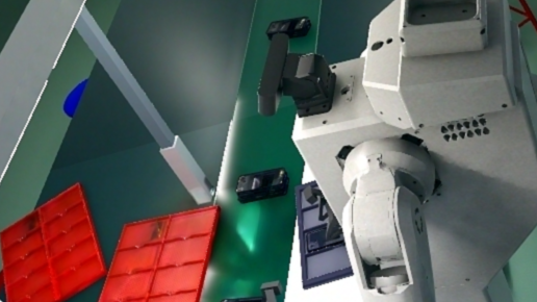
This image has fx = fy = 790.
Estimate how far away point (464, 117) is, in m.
1.20
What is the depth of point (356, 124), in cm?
131.6
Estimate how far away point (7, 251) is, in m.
2.84
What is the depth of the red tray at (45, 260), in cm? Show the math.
Actual size ≈ 36.4 cm
Edge pixels: (5, 283), (94, 227)
Apparent size = sqrt((94 - 5)^2 + (283 - 227)^2) = 105 px
Depth = focal length * actual size / apparent size = 790 * 36.4 / 105 = 273.9 cm
